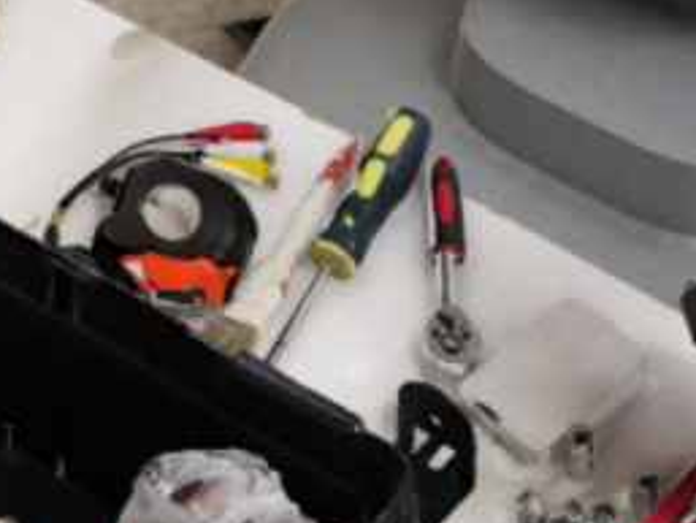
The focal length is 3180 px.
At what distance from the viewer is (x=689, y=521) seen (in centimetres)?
157.3

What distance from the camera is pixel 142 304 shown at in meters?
1.491

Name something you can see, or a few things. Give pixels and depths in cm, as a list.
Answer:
- black tape measure (182,245): 164.7 cm
- black bracket (429,505): 159.9 cm
- white plastic box (532,372): 163.0 cm

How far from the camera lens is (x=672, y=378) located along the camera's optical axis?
1656 millimetres

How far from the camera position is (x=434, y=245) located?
1.689 metres

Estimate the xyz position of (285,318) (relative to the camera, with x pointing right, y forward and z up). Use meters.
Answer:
(-0.033, 1.679, -0.030)

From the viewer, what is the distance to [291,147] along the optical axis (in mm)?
1757

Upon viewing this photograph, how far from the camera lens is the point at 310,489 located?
148.4 cm

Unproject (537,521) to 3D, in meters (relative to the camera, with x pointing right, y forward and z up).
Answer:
(0.094, 1.575, -0.129)

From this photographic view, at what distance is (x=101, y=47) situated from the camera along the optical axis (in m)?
1.805

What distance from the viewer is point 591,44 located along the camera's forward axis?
2.013 m

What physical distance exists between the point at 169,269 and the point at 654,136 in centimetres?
43.4
